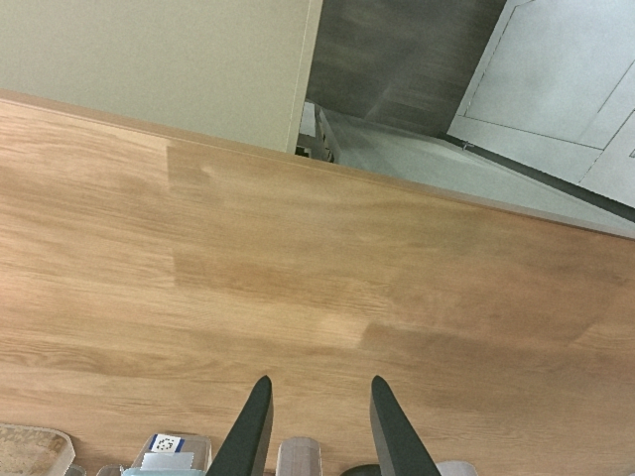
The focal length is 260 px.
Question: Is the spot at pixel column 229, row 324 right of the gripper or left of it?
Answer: left

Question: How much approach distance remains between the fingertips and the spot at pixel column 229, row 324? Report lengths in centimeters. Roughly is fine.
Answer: 15 centimeters

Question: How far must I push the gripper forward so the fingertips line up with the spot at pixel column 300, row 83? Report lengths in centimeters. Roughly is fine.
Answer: 16 centimeters

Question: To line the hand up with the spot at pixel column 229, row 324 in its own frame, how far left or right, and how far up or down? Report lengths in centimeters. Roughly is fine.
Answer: left: 9 centimeters; down: 7 centimeters

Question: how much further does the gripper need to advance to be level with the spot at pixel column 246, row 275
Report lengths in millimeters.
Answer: 132 millimeters

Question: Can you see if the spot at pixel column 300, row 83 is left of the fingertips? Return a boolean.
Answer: true

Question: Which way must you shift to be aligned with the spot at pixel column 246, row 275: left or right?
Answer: left

